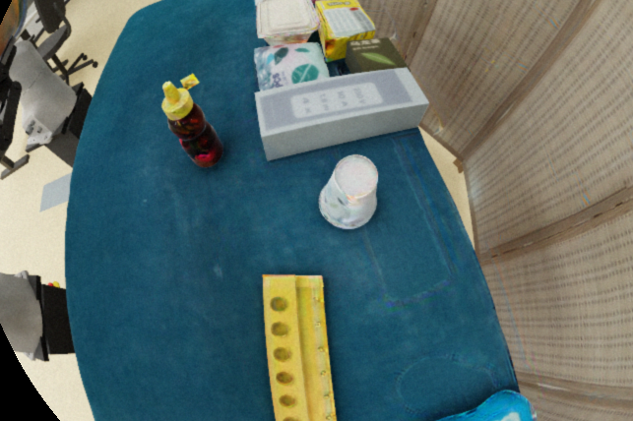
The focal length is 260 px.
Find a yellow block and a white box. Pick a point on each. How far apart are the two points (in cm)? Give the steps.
Yellow block: pixel (305, 319), depth ≈ 28.0 cm
White box: pixel (284, 122), depth ≈ 33.7 cm
Gap in the image plane ≈ 24.4 cm
Depth gap = 33.7 - 28.0 = 5.7 cm
Total distance = √(gap in the image plane² + depth gap²) = √(24.4² + 5.7²) = 25.1 cm
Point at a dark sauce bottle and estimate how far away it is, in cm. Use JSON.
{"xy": [198, 131], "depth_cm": 29.5}
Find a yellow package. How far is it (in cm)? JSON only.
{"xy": [334, 36], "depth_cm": 43.2}
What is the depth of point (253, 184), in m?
0.361
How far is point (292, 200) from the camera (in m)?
0.357
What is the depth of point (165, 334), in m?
0.248
